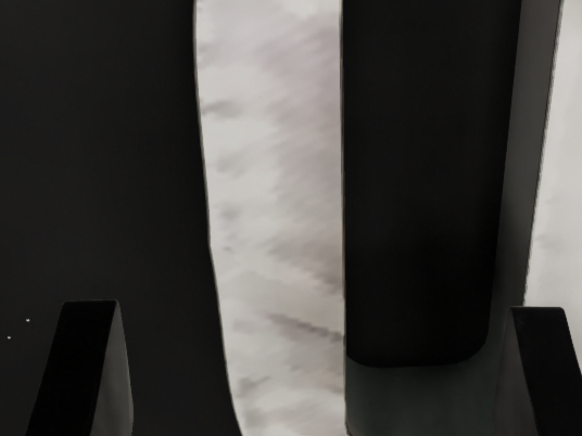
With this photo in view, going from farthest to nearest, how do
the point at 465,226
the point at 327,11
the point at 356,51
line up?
the point at 465,226, the point at 356,51, the point at 327,11

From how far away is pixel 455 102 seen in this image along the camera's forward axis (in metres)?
0.168

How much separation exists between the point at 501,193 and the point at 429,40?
0.033 m

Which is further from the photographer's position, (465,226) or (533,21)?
(465,226)

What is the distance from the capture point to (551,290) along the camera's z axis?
16.4 centimetres

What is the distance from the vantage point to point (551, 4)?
13.9 cm

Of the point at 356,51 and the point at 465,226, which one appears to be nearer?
the point at 356,51

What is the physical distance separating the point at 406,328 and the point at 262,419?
0.035 m

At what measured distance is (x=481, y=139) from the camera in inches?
6.79

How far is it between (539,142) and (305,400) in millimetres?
60

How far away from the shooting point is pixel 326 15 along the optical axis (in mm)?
135

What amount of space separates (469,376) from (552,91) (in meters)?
0.073

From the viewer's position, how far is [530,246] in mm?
159

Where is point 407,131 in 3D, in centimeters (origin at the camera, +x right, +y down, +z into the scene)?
(1.9, -1.4, 17.1)

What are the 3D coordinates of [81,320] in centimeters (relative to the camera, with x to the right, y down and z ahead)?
(-2.6, 1.3, 13.1)

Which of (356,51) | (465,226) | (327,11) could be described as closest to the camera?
(327,11)

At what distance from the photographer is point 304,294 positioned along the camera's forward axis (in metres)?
0.163

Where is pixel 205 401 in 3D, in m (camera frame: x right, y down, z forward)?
(-0.017, 0.037, 0.208)

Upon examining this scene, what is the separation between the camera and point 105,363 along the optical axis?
4.97 inches

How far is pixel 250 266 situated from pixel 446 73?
0.143 feet

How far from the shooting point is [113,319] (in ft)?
0.433
